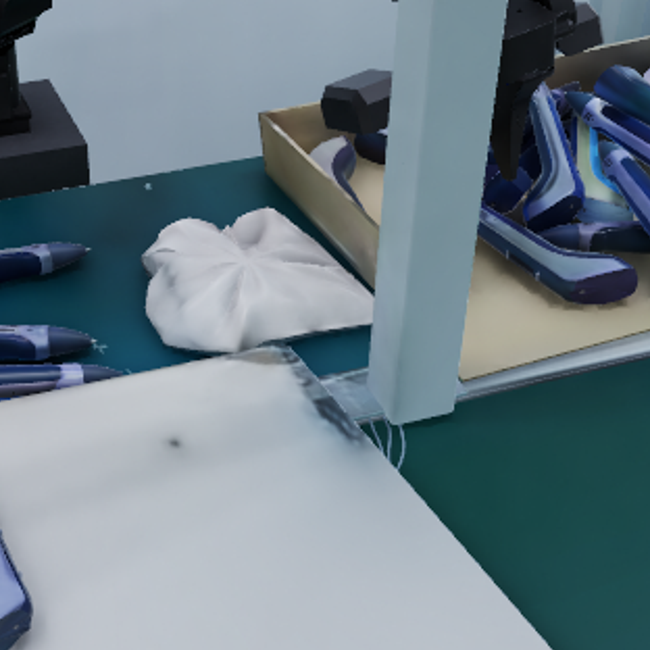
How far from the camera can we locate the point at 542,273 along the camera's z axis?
37.45 inches

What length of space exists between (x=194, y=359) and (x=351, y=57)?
184.8 centimetres

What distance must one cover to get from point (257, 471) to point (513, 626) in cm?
17.1

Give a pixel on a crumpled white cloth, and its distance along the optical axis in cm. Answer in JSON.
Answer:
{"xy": [205, 305], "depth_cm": 88.4}

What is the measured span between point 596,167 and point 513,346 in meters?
0.222

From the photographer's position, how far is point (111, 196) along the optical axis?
41.49 inches

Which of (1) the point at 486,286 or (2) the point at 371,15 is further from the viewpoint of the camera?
(2) the point at 371,15

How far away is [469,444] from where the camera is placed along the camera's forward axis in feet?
2.703

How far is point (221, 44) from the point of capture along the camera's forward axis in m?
2.511

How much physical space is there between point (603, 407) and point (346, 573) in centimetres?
24.0

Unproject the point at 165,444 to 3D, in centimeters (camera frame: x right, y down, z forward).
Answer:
(-9.4, 7.0, 78.1)

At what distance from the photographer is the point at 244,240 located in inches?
37.21

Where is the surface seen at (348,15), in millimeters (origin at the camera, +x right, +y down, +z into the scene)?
(44, -591, 2589)

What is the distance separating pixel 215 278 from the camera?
90.4cm

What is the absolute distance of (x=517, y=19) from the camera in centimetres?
82.1

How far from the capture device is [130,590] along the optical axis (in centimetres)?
68.5
